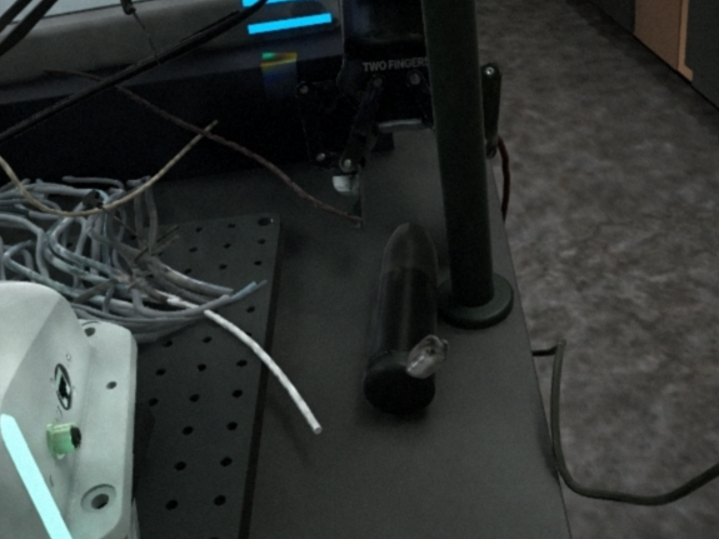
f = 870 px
- How far does the black cylinder at 389,382 sit from the spot at pixel 168,508 (cm)? Just the number.
= 13.4
- Depth difference? the spot at pixel 633,175 vs. the spot at pixel 219,208. In cm, please. Just the number.
= 170.2
- In terms of distance from the camera, does the black cylinder at 389,382 exceed the spot at pixel 206,3? Write 1 for yes and 0 for no.
= 0
- Tell me how far into the scene the spot at pixel 693,329 sits, measured from the camera. In cm, please. Just the number.
= 188.4
- Is it more than 30 cm from the camera to the spot at pixel 168,508? Write 1 for yes and 0 for no.
= 1
- By how much does the camera's distance to the spot at pixel 633,219 exceed its distance to the spot at pixel 184,190 (cm)? Just the number.
= 150.8
- How far do you reckon the spot at pixel 693,329 is from the spot at pixel 219,208 (cm)? Just the number.
= 146.2
- How distant is the spot at pixel 633,175 from the spot at pixel 184,190 (cm)? Just the number.
= 191.4
